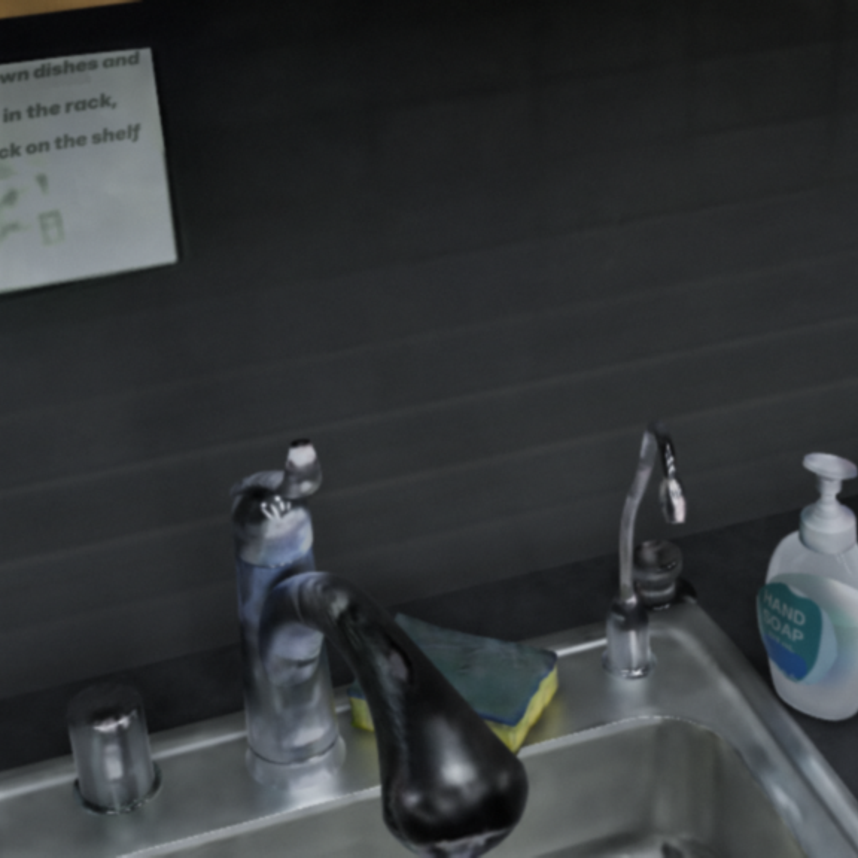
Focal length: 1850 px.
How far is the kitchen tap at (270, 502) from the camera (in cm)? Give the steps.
True size ≈ 3.8 cm
Edge pixels: (234, 502), (308, 502)
Apparent size = 308 - 234 = 74 px
Distance = focal length × true size / apparent size = 1850 × 3.8 / 74 = 95.0 cm
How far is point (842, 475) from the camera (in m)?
1.01
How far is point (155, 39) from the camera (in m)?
0.96
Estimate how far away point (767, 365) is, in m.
1.21
